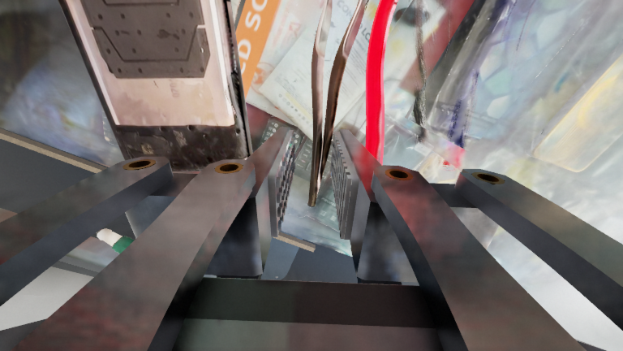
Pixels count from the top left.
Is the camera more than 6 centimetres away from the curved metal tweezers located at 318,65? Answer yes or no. yes
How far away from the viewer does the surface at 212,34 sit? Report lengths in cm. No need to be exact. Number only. 9
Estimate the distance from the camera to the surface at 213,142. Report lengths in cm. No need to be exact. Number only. 11
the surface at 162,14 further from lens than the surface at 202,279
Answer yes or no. yes
